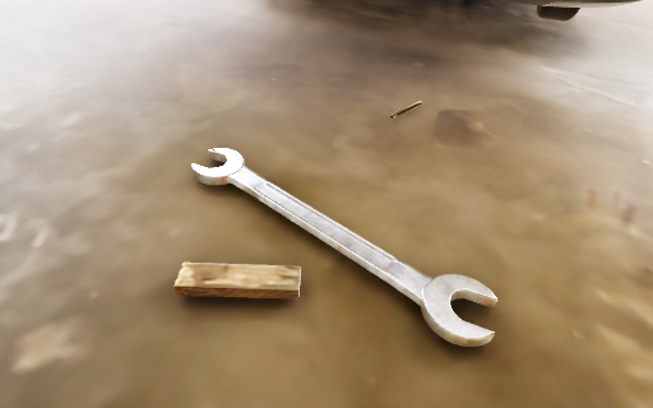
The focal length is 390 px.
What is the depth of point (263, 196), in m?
0.23
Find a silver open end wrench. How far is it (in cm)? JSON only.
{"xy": [371, 256], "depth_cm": 20.1}
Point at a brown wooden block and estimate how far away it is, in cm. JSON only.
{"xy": [204, 274], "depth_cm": 18.4}
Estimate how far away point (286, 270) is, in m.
0.19
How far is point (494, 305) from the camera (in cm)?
18.4
